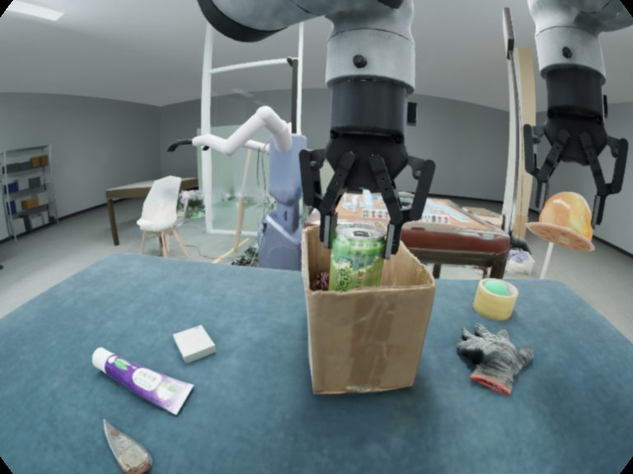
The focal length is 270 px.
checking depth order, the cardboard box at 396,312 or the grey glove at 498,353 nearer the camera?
The cardboard box.
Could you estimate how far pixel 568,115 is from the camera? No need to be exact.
Around 17 cm.
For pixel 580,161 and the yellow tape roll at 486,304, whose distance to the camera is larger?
The yellow tape roll at 486,304.
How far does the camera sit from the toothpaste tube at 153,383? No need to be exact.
Around 25 cm.
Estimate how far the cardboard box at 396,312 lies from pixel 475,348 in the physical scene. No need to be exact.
Around 18 cm.
